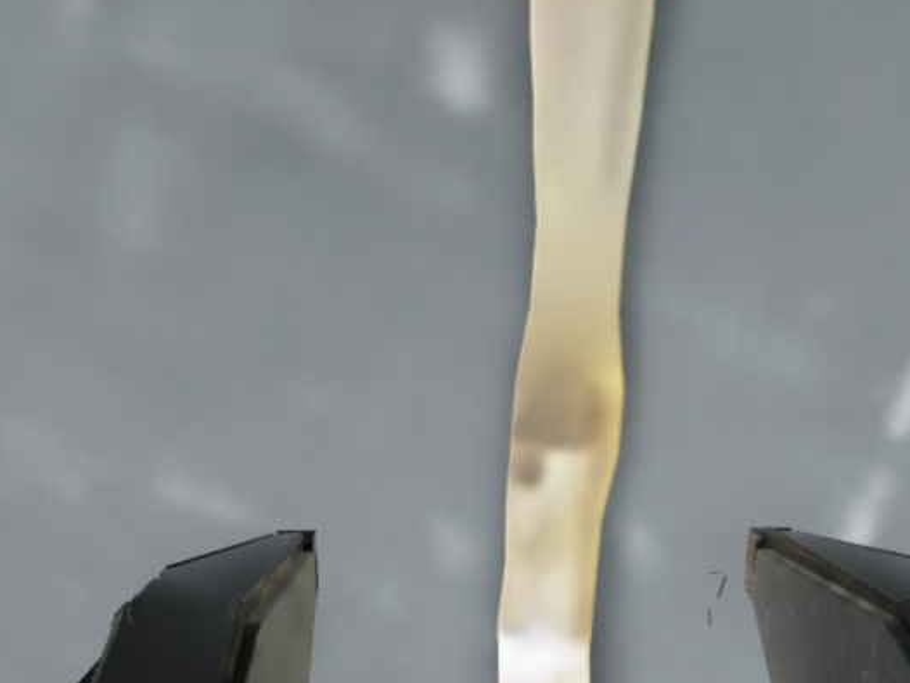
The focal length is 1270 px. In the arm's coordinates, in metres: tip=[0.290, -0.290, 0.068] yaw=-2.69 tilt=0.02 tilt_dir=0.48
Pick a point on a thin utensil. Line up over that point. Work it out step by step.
Thin utensil: at (582, 196)
Where the gripper would land: (509, 338)
Offset right in the image ~ 0.007 m
Offset up in the image ~ 0.018 m
Image right, in the arm's axes = (cos(yaw), sin(yaw)) = (cos(-2.69), sin(-2.69)) = (-0.900, -0.436)
Image up, in the arm's axes = (-sin(yaw), cos(yaw)) = (0.436, -0.900)
Move = offset right * image right + offset up * image up = 0.007 * (-0.900, -0.436) + 0.018 * (0.436, -0.900) = (0.002, -0.019) m
Target = tip + move = (0.290, -0.290) + (0.002, -0.019) = (0.292, -0.309) m
Distance to move = sqrt(0.002**2 + (-0.019)**2) = 0.019 m
Lined up before the move (within 0.02 m)? 0.019 < 0.02, so yes
